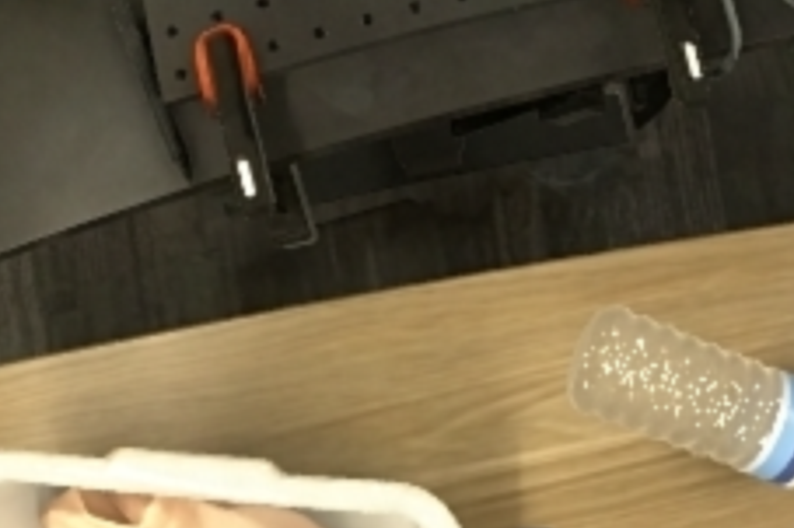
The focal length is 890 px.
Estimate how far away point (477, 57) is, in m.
0.448
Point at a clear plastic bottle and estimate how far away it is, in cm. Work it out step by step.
Pixel: (778, 428)
Edges: (705, 454), (744, 357)
Size in pixels = √((744 − 705)² + (454 − 357)²) = 105 px
Physical size ≈ 5.7 cm
Depth = focal length × physical size / size in pixels = 890 × 5.7 / 105 = 48.3 cm
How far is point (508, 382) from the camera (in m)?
0.509
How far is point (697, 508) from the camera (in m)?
0.524
